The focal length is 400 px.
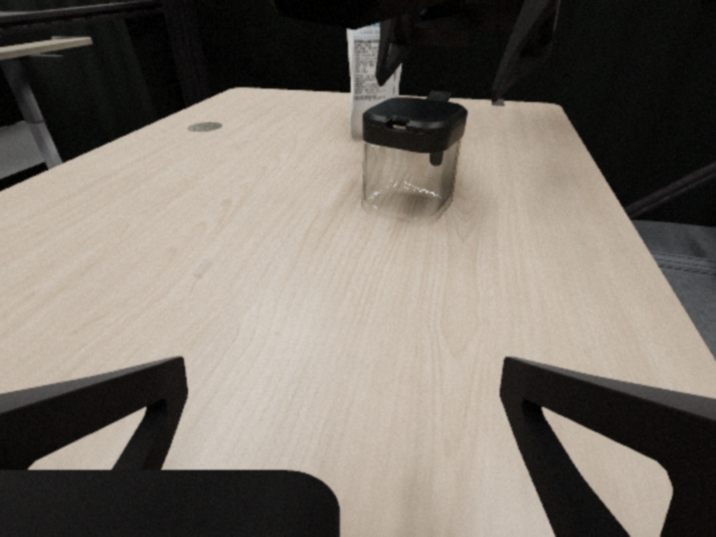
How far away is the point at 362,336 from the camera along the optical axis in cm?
23.9

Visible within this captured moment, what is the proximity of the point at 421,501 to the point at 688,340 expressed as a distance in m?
0.191

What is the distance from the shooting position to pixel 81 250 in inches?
12.22

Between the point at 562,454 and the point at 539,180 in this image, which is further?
the point at 539,180

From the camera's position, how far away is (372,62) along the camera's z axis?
472 millimetres

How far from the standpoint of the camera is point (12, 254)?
1.000 ft

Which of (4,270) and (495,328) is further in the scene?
(4,270)

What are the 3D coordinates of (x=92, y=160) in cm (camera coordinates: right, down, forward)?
(-32.1, -13.0, 46.8)

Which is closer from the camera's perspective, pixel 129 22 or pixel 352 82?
pixel 352 82

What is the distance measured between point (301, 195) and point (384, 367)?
226 millimetres

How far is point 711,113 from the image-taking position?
1435 millimetres

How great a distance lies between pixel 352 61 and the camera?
0.476m

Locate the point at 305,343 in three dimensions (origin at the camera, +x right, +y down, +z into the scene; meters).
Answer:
(-0.031, 0.044, 0.234)

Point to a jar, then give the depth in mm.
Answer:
[391,133], 305 mm

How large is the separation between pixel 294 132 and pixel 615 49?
1.359 metres

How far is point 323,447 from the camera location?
0.597ft

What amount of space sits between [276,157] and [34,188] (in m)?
0.255

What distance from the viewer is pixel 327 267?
11.63 inches
